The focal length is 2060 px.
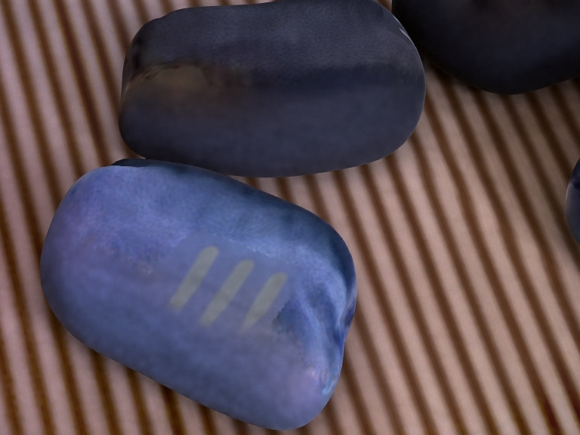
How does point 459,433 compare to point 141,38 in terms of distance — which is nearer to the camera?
point 459,433

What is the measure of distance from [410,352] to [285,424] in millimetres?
49

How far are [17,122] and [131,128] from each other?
4.4cm

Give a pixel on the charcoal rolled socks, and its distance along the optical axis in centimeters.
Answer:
(191, 91), 57.8 centimeters

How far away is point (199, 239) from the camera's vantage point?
530 mm

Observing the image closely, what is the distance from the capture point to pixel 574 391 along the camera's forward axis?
554mm

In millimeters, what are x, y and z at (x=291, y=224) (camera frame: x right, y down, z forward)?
(0, 2, 533)

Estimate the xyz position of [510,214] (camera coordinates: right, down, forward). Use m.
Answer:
(0.064, -0.001, 0.594)

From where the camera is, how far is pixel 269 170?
0.59 meters

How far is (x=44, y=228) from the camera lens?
1.925 feet

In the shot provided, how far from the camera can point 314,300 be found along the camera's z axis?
20.62 inches

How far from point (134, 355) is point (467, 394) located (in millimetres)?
90

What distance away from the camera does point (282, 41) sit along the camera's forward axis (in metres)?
0.58

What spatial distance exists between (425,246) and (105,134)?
10.2cm

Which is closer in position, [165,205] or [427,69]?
[165,205]

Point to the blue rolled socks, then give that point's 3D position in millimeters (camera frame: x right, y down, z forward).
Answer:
[204, 266], at (-22, 13, 525)

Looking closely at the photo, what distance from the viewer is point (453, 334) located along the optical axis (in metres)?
0.57

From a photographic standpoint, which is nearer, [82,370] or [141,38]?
[82,370]

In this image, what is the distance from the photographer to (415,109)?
59.0 cm
